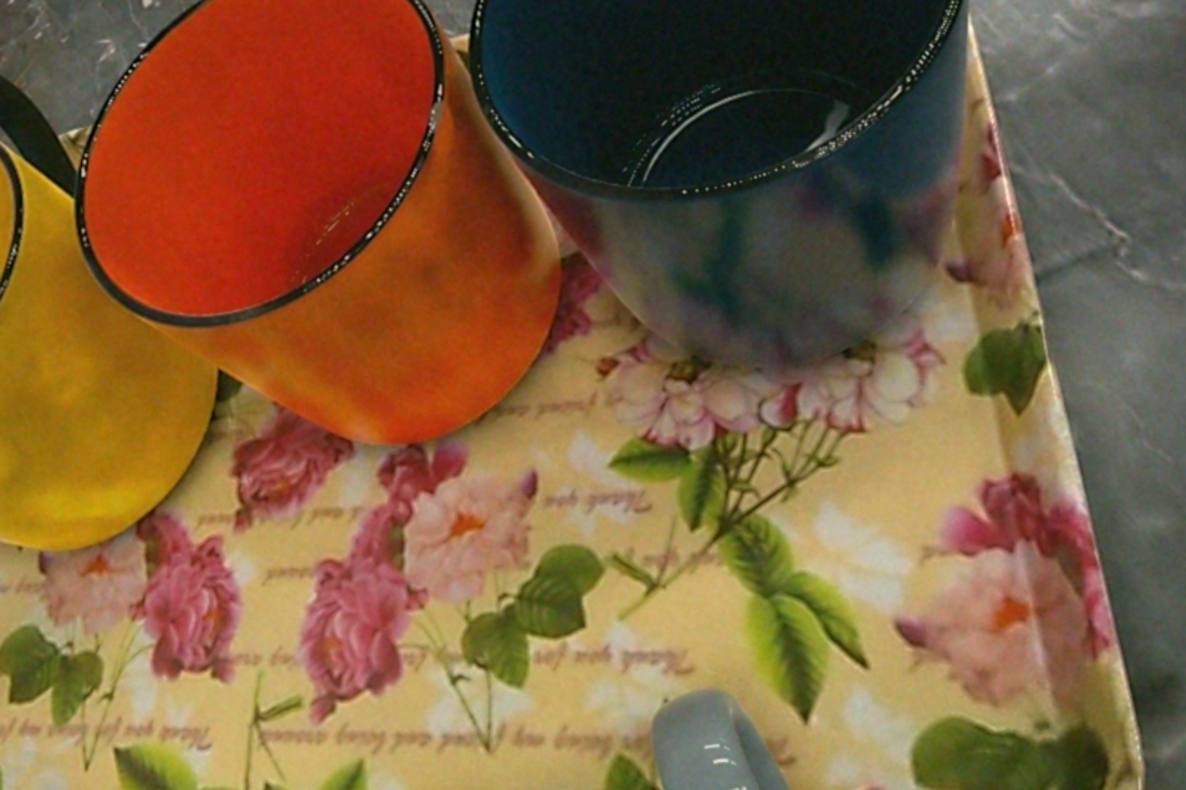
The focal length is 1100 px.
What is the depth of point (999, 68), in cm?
26.9
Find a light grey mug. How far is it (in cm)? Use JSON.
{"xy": [690, 752], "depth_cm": 15.9}
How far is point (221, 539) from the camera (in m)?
0.286
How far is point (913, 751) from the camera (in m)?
0.207
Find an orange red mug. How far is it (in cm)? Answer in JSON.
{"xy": [302, 191], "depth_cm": 30.1}
